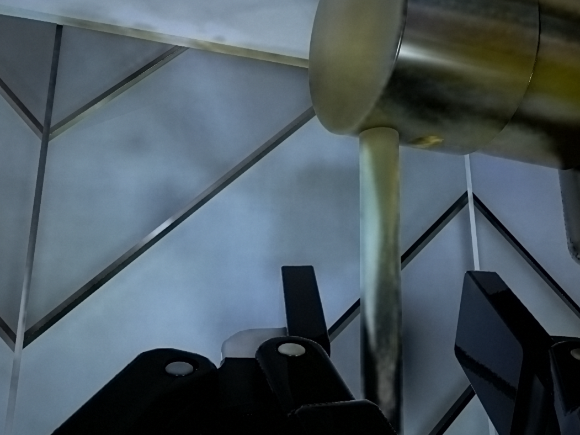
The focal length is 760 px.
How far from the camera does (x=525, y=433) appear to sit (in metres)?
0.14

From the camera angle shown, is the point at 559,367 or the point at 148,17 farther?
the point at 148,17

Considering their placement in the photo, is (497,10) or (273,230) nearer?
(497,10)

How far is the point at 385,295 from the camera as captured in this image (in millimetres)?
148

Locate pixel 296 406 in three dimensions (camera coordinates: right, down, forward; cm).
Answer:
(0.1, 2.6, 10.7)

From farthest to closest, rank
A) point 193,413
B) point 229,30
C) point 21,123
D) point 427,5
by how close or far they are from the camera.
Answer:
point 229,30, point 21,123, point 427,5, point 193,413

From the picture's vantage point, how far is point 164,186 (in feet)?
0.79

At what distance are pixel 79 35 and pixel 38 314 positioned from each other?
94mm

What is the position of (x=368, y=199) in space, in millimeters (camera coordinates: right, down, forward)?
(16, -4, 153)

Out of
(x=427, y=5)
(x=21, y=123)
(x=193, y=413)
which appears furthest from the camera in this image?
(x=21, y=123)

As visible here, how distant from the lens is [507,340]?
14.2 cm

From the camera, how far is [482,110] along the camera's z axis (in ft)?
0.51

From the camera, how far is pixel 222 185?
24.7 cm

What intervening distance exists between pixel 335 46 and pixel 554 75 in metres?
0.05

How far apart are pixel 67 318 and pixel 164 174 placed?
0.06 m

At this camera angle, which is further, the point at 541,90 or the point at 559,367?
the point at 541,90

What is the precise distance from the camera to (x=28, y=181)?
22.7cm

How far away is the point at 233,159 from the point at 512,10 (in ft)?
0.40

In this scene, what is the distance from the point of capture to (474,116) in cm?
15.5

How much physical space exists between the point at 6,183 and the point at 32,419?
0.07m

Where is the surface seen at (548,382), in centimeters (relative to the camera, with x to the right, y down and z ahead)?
(4.2, 2.7, 12.6)

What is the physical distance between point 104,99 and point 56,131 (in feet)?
0.06

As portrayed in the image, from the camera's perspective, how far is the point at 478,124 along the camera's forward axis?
15.7cm
